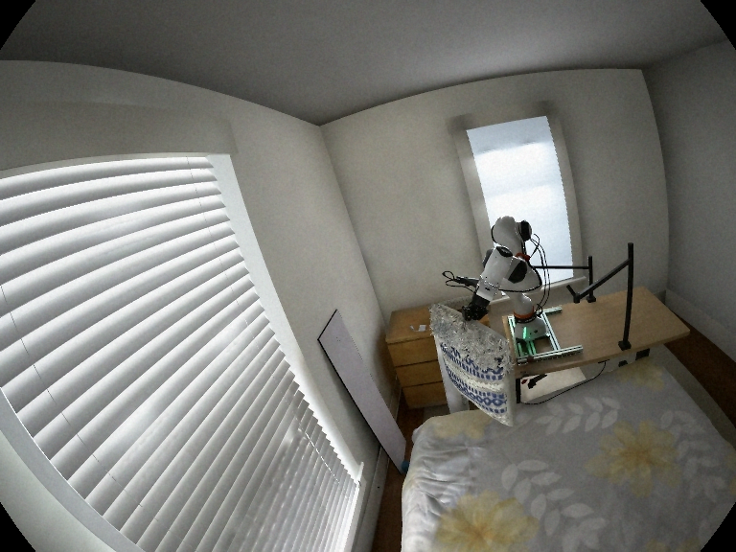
As far as I can tell, the spot at pixel 130,58 is 51 cm from the camera.
As far as I can tell, the wooden furniture at pixel 406,349 is 218 cm from the camera.
As far as I can tell, the spot at pixel 245,164 is 116 cm from the camera.
As far as I can tell, the spot at pixel 358,128 is 222 cm from the camera.
As far as I can tell, the spot at pixel 127,61 is 51 cm from the camera.
